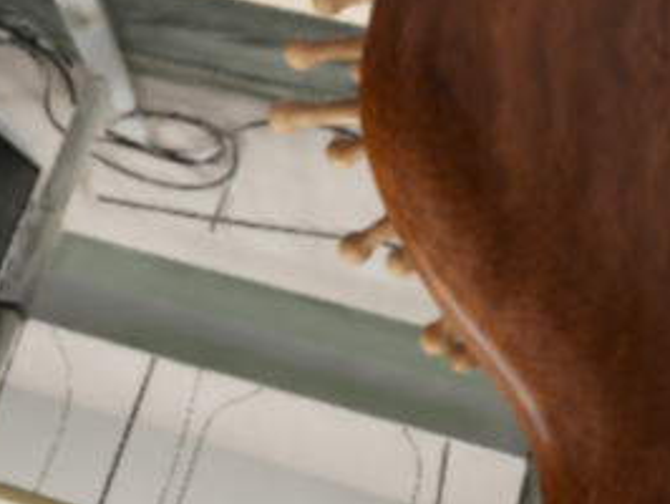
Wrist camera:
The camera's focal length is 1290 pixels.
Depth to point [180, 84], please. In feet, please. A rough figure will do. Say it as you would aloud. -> six feet
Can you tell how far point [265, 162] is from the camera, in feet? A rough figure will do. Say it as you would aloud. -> seven feet
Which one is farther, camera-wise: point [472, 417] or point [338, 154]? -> point [472, 417]
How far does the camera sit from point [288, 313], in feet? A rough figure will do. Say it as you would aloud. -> six feet
